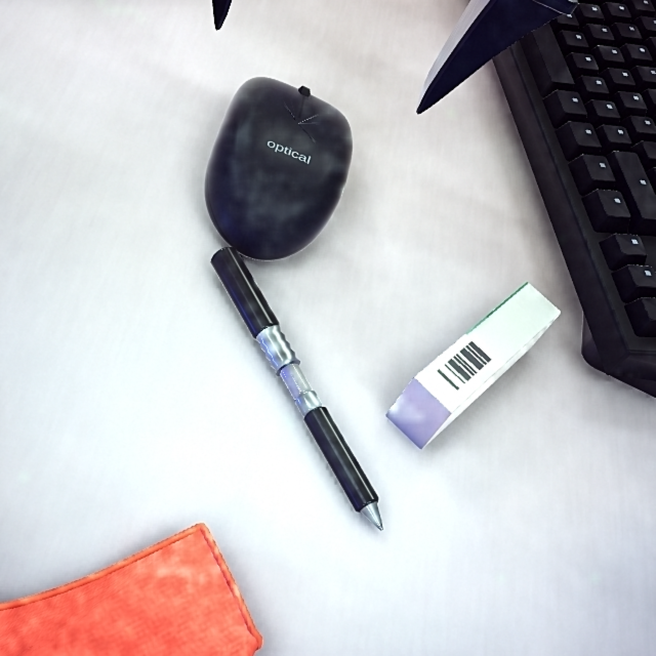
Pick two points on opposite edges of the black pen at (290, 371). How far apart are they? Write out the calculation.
True size ≈ 12.9 cm
Edges: (219, 250), (383, 529)
Size in pixels = √((383 − 219)² + (529 − 250)²) = 324 px
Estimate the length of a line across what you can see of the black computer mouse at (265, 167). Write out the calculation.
True size ≈ 5.8 cm
Edges: (211, 150), (342, 193)
Size in pixels = √((342 − 211)² + (193 − 150)²) = 138 px
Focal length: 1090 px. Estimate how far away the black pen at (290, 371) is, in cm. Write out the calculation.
Distance = focal length × true size / size in pixels = 1090 × 12.9 / 324 = 43.4 cm
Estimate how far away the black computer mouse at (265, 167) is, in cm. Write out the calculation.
Distance = focal length × true size / size in pixels = 1090 × 5.8 / 138 = 45.8 cm
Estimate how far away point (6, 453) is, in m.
0.36
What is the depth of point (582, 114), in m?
0.56
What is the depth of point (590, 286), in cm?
50.2
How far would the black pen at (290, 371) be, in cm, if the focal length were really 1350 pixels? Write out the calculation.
Distance = focal length × true size / size in pixels = 1350 × 12.9 / 324 = 53.8 cm
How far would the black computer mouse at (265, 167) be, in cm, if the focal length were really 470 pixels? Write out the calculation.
Distance = focal length × true size / size in pixels = 470 × 5.8 / 138 = 19.8 cm
